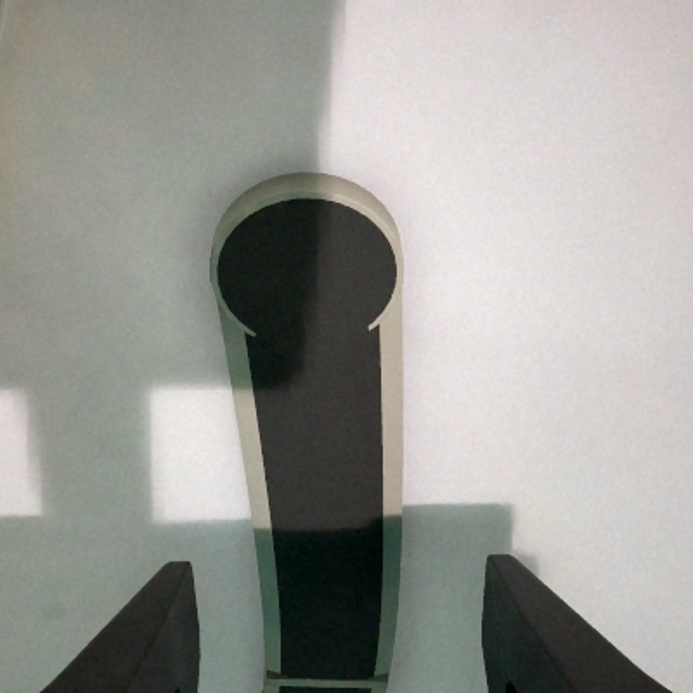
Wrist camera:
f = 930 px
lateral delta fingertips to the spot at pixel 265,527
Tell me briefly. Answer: It comes to 0.009 m left.
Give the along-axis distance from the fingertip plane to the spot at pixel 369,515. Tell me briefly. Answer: 0.005 m.
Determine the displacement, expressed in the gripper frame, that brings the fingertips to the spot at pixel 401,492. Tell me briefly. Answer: Go 0.008 m right, 0.011 m up and 0.006 m forward.
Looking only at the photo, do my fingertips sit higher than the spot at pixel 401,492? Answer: No.
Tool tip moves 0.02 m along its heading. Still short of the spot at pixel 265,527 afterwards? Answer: no
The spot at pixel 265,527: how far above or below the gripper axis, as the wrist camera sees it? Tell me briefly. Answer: I'd say 0.005 m up.
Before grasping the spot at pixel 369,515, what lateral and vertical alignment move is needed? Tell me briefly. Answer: I'd say 0.004 m right and 0.008 m up.
